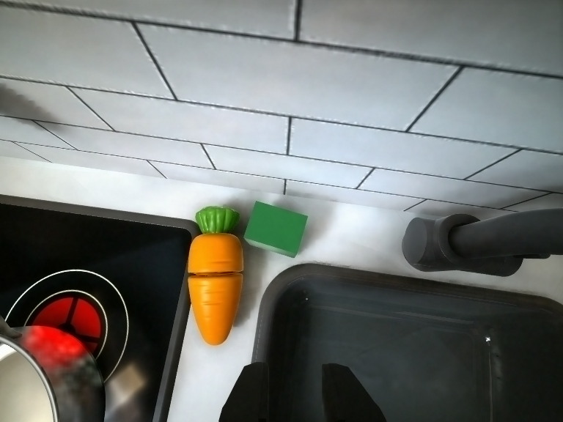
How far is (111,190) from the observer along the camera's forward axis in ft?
0.727

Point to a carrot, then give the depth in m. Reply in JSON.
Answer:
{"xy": [219, 294], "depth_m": 0.169}

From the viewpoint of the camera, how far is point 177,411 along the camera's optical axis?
184mm

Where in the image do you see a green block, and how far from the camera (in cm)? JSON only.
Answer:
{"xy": [268, 233], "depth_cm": 17.5}

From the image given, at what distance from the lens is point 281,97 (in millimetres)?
103

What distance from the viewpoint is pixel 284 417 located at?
233 mm

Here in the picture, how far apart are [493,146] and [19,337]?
0.866 feet

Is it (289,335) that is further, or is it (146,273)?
(289,335)

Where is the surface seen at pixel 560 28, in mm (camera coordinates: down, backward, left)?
(-44, -64, -67)

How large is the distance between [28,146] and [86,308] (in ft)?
0.411

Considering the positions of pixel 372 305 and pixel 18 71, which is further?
pixel 372 305

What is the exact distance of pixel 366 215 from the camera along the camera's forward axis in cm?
21.8

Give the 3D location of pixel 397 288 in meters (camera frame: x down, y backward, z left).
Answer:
(0.057, -0.200, -0.086)

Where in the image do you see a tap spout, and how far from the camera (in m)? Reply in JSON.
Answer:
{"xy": [523, 231], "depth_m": 0.118}

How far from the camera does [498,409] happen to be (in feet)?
0.758

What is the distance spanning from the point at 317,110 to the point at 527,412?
289 mm

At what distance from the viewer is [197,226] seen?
0.698 feet

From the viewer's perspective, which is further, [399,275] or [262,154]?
[399,275]

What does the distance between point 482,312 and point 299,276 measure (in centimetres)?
16.4

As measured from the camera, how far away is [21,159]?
0.228 metres
